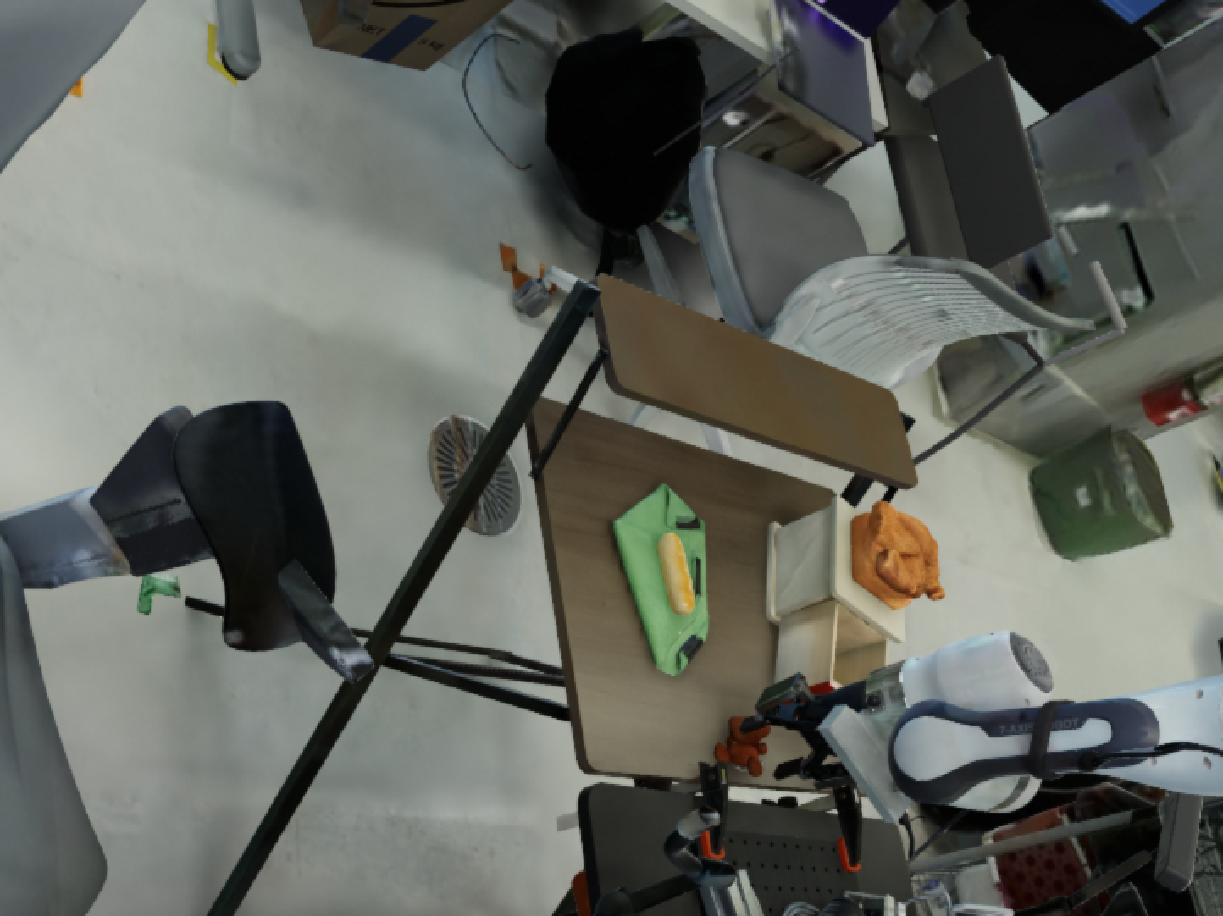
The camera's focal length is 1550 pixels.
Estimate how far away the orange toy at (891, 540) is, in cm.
197.0
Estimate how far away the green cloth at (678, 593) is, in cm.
188.1
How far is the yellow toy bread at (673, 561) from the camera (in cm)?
186.7
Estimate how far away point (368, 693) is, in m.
2.43
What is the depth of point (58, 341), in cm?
223.5
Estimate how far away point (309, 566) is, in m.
1.33
